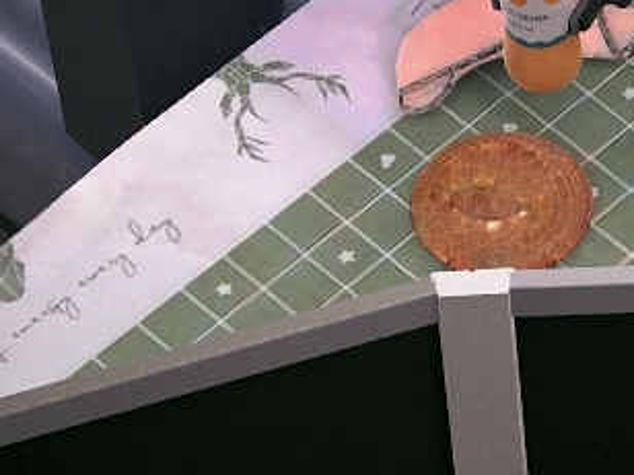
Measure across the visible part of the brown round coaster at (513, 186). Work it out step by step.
True size ≈ 15.5 cm
Edges: (410, 206), (592, 196)
Size in the image = √((592 - 410)² + (206 - 196)²) = 182 px
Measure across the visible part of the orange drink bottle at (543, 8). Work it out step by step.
True size ≈ 6.0 cm
Edges: (502, 13), (574, 5)
Size in the image = √((574 - 502)² + (13 - 5)²) = 72 px
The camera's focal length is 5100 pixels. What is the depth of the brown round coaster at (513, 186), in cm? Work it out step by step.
Distance = focal length · true size / size in the image = 5100 · 15.5 / 182 = 434.3 cm
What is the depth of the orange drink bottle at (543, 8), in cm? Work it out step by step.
Distance = focal length · true size / size in the image = 5100 · 6.0 / 72 = 425.0 cm
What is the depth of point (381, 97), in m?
4.401
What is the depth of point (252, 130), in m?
4.384
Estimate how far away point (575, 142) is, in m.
4.364
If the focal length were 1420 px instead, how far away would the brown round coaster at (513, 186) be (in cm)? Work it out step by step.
Distance = focal length · true size / size in the image = 1420 · 15.5 / 182 = 120.9 cm
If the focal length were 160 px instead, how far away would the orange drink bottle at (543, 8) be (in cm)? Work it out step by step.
Distance = focal length · true size / size in the image = 160 · 6.0 / 72 = 13.3 cm
